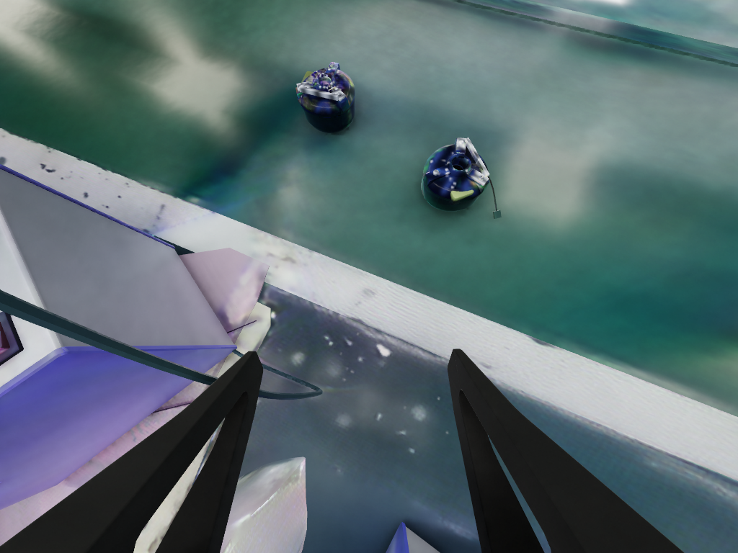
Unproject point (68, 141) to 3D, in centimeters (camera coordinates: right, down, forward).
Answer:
(-38.0, -17.1, 33.0)

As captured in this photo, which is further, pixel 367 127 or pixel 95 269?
pixel 367 127

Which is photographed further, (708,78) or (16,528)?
(708,78)

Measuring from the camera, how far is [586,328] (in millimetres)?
249

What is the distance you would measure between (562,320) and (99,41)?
2.284ft

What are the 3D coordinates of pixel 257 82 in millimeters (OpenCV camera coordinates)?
(-146, -254, 342)

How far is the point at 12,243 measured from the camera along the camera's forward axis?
0.127 m

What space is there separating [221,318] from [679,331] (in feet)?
1.447

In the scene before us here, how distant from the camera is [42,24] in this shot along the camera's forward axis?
1.266ft

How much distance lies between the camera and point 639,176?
0.940 feet

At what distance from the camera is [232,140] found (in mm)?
320

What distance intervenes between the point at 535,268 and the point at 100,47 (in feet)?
2.109

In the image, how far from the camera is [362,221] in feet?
0.939

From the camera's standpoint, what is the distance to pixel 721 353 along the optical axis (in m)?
0.239

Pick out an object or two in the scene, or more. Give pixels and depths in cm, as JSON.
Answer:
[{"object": "dark blue cylinder", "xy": [445, 178], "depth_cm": 25.1}]

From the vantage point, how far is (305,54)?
0.351 metres

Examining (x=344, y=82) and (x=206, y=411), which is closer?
(x=206, y=411)

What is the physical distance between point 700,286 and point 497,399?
1.107 feet
